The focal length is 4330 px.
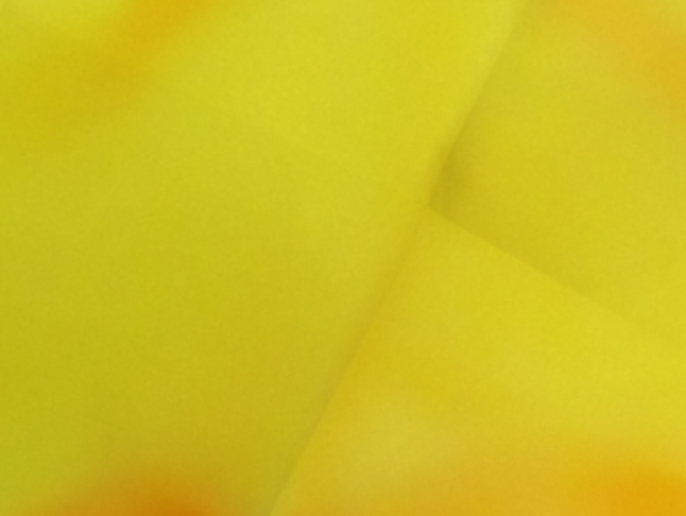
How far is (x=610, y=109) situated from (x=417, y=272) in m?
0.03

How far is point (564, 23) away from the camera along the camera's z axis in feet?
1.38

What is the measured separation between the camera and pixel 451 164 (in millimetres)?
425

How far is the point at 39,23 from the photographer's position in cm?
41.6

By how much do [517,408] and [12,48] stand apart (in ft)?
0.20

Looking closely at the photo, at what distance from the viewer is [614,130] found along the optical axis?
421 millimetres

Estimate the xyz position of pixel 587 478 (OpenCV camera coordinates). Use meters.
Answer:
(0.024, 0.022, 0.424)

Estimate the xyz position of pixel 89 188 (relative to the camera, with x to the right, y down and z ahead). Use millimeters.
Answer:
(-25, -7, 420)

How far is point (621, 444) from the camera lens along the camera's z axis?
424mm

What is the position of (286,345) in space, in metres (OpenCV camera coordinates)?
(-0.006, 0.009, 0.427)

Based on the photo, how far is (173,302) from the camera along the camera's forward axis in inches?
16.72

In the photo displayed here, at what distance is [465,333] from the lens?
1.396 ft

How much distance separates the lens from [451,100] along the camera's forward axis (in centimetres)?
42.0

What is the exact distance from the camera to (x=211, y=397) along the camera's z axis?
0.43 metres

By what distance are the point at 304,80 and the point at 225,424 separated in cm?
3.6
